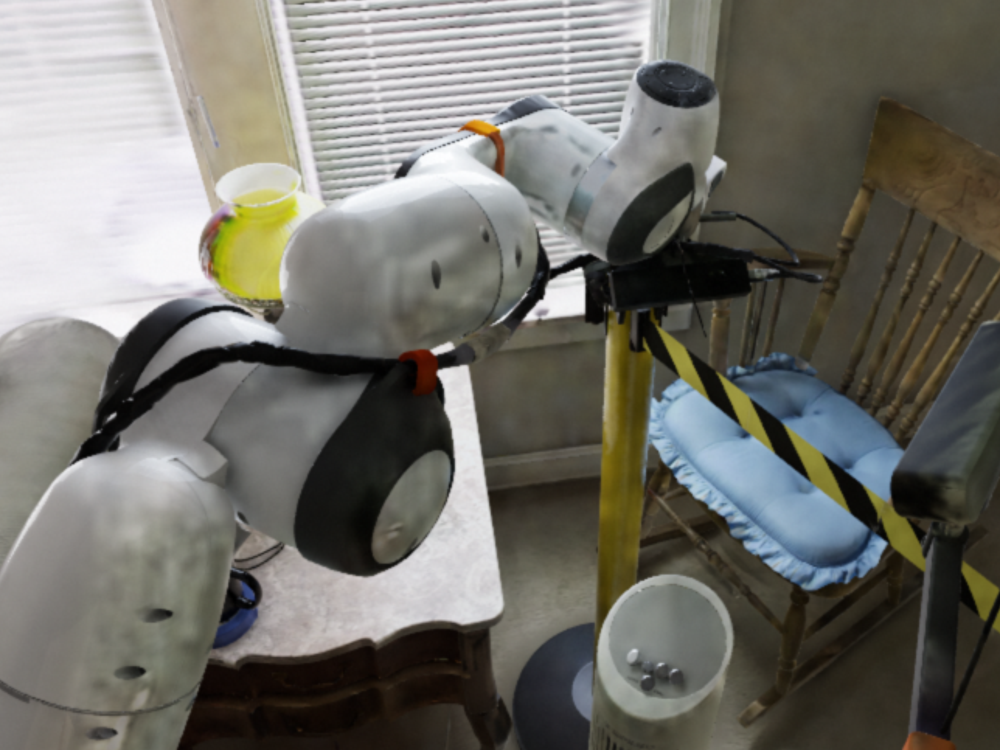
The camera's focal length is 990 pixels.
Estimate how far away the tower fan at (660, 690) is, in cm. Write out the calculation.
True span ≈ 14.4 cm
Edges: (594, 684), (721, 696)
Span in the image = sqrt((721 - 594)^2 + (696 - 684)^2) = 128 px
Distance = focal length * true span / span in the image = 990 * 14.4 / 128 = 111.4 cm
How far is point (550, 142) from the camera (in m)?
0.835
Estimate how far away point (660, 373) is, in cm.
211.3
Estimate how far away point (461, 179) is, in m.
0.633
